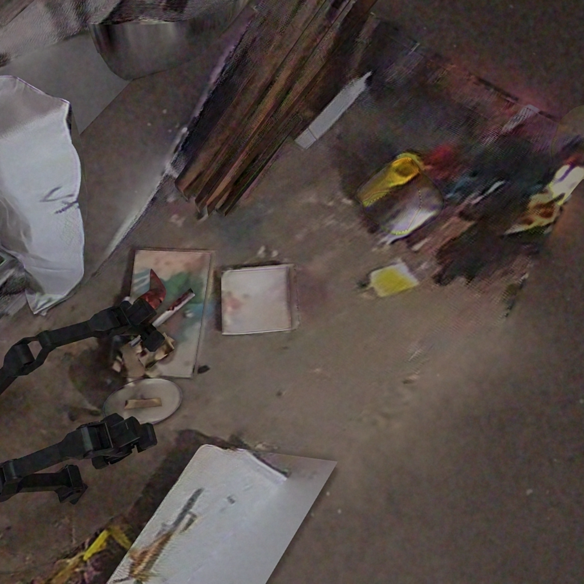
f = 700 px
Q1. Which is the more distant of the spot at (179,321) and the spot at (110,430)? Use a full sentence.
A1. Between the spot at (179,321) and the spot at (110,430), the one lying at greater depth is the spot at (179,321).

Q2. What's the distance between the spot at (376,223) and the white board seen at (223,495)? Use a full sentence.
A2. Measured in 3D, the distance from the spot at (376,223) to the white board seen at (223,495) is 1.07 meters.

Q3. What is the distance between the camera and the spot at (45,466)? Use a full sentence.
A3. The spot at (45,466) has a depth from the camera of 1.69 meters.

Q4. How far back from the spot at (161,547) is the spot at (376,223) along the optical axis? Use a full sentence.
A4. The extra depth of the spot at (376,223) over the spot at (161,547) is 0.51 meters.

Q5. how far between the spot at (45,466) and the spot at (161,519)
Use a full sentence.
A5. The segment joining the spot at (45,466) and the spot at (161,519) has a length of 0.45 meters.

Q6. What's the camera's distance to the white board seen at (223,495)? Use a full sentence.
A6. In camera coordinates, the white board seen at (223,495) has a depth of 2.05 meters.

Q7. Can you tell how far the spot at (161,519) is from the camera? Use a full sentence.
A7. The spot at (161,519) has a depth from the camera of 2.02 meters.

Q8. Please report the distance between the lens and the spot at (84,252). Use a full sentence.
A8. The spot at (84,252) is at a depth of 2.26 meters.

